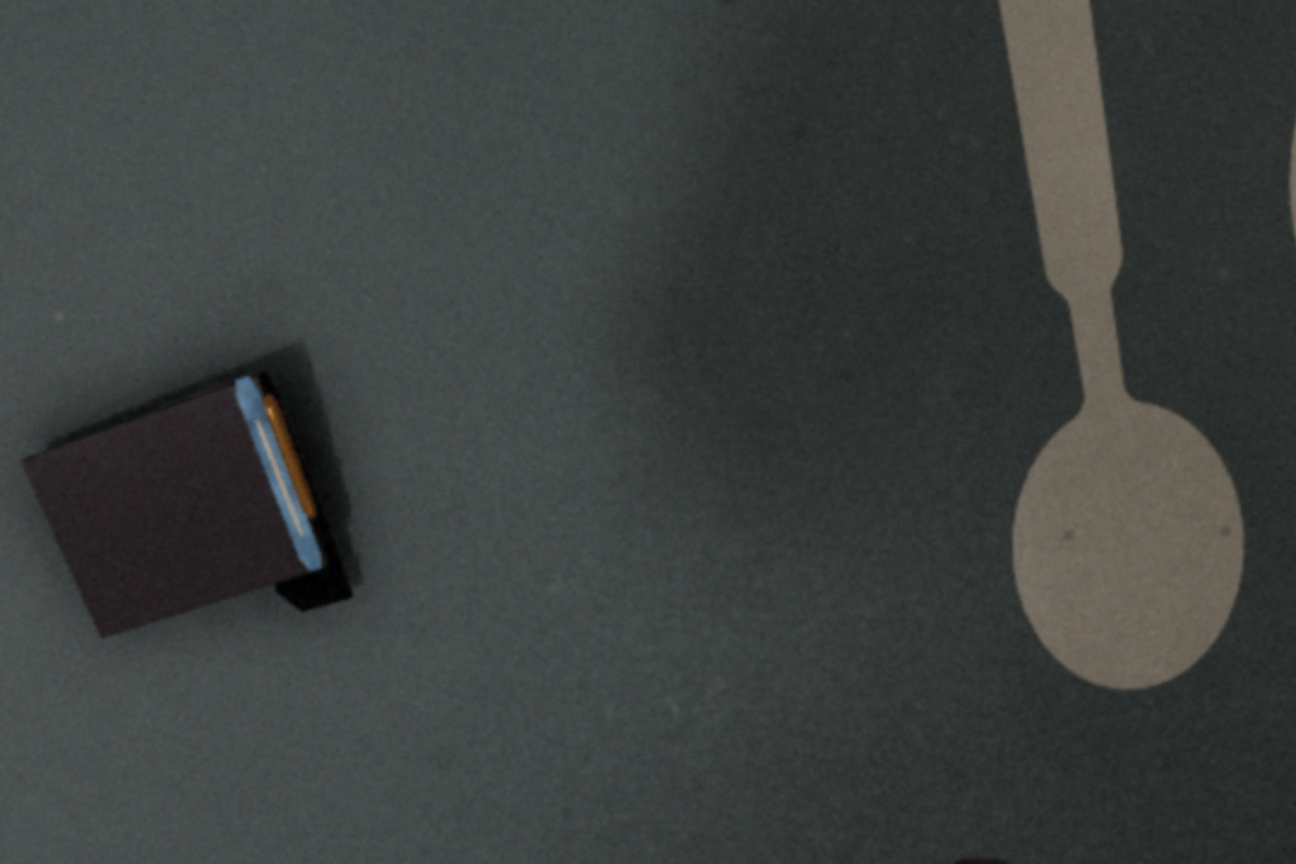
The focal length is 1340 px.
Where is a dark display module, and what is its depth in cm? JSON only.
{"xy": [195, 486], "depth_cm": 16.4}
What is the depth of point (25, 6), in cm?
15.4
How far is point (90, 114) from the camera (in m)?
0.158
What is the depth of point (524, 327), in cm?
16.7
